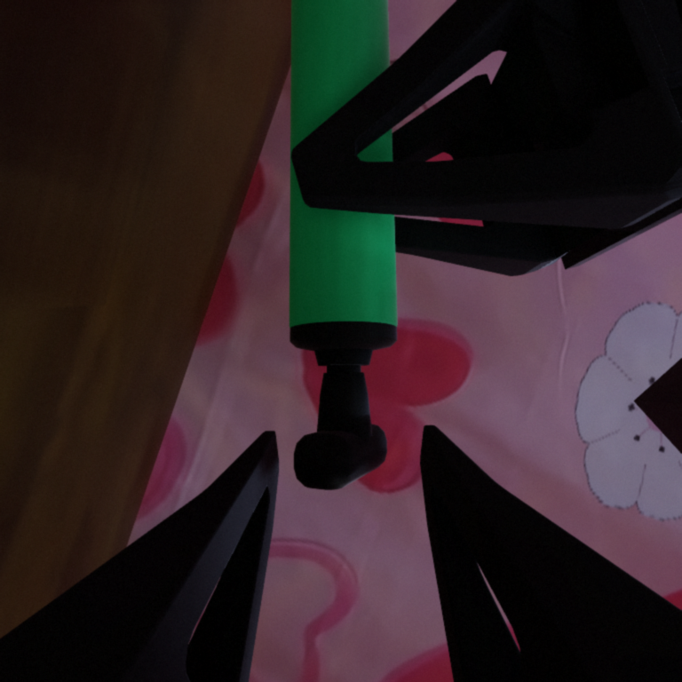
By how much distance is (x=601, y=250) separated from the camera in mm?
143

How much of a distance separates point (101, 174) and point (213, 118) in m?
0.11

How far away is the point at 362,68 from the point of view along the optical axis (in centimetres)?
10.6

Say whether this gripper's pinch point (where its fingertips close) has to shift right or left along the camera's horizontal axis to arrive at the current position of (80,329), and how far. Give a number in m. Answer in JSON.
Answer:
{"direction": "left", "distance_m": 0.135}

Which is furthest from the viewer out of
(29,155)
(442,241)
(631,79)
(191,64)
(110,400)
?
(110,400)

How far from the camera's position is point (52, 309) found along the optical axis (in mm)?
187

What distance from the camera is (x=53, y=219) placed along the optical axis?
0.17 m

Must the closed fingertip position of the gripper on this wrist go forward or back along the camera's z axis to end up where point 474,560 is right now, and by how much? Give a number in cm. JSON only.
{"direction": "back", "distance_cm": 2.3}

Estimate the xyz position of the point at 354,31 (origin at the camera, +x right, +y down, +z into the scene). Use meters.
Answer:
(0.004, -0.080, 0.106)

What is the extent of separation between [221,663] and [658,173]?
0.13 meters

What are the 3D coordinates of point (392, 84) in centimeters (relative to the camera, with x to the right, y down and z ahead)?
(1.2, -6.0, 9.6)

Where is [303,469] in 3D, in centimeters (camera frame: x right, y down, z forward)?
(-0.9, 3.0, 9.5)

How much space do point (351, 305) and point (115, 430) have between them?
0.24 m

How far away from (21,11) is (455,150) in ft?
0.49

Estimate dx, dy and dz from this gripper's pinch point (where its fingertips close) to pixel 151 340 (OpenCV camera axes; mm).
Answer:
(-133, -30, 167)

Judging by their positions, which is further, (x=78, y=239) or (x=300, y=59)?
(x=78, y=239)

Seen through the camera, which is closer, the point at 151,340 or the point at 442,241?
the point at 442,241

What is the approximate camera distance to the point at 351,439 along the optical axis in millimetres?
100

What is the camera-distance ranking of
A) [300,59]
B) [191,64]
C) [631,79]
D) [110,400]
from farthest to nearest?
[110,400] → [191,64] → [300,59] → [631,79]

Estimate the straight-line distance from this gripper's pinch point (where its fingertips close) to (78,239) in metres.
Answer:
0.16

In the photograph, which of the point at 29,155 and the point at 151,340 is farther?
the point at 151,340

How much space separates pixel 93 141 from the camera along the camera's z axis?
0.18 metres

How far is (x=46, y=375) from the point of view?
0.20 metres

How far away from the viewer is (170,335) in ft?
1.01

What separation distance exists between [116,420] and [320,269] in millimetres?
235

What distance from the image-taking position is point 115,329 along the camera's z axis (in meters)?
0.24

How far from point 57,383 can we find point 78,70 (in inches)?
5.51
